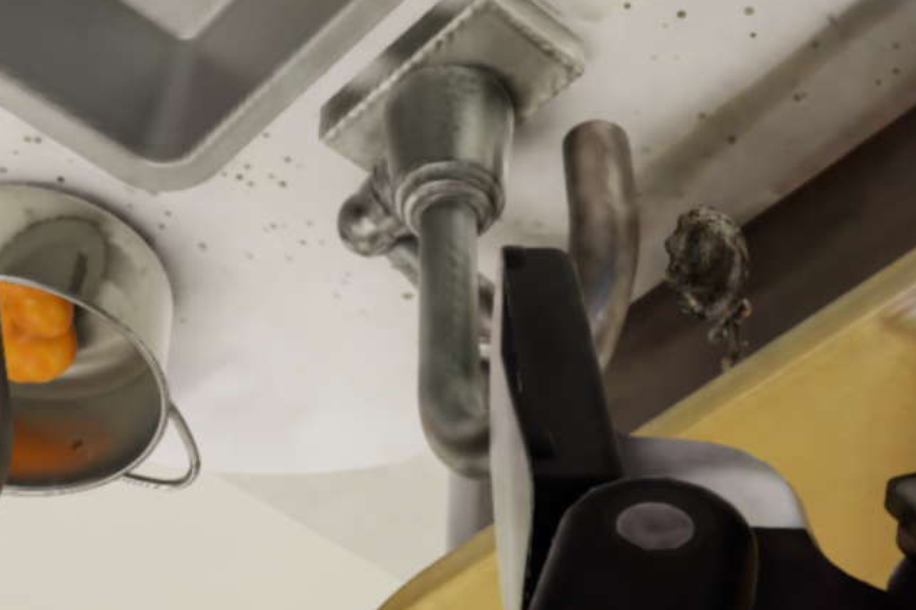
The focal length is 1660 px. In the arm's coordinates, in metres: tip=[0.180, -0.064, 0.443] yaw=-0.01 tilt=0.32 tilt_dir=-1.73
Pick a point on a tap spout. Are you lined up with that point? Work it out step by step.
Tap spout: pixel (458, 294)
Spot straight below the gripper: above the picture
Offset right in the picture ~ 0.018 m
Offset up in the picture ~ -0.267 m
Picture right, in the arm's axes = (cos(yaw), sin(yaw)) = (cos(-0.01), sin(-0.01)) = (1.000, -0.010)
Picture up, in the arm's axes = (-sin(yaw), cos(yaw)) = (0.010, 1.000)
Move = offset right * picture right + offset up * picture up = 0.018 * (1.000, -0.010) + (-0.267) * (0.010, 1.000) = (0.015, -0.267) m
Target = tip + move = (0.180, -0.064) + (0.015, -0.267) = (0.195, -0.331) m
Distance to move = sqrt(0.015**2 + (-0.267)**2) = 0.267 m
Lined up (within 0.02 m)? 0.267 >= 0.02, so no
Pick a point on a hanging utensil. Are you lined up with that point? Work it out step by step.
Hanging utensil: pixel (706, 294)
Spot straight below the gripper: above the picture
Offset right in the picture ~ 0.102 m
Offset up in the picture ~ -0.301 m
Picture right, in the arm's axes = (cos(yaw), sin(yaw)) = (cos(-0.01), sin(-0.01)) = (1.000, -0.010)
Picture up, in the arm's axes = (-sin(yaw), cos(yaw)) = (0.010, 1.000)
Move = offset right * picture right + offset up * picture up = 0.102 * (1.000, -0.010) + (-0.301) * (0.010, 1.000) = (0.099, -0.302) m
Target = tip + move = (0.180, -0.064) + (0.099, -0.302) = (0.279, -0.366) m
Distance to move = sqrt(0.099**2 + (-0.302)**2) = 0.318 m
Lined up (within 0.02 m)? 0.318 >= 0.02, so no
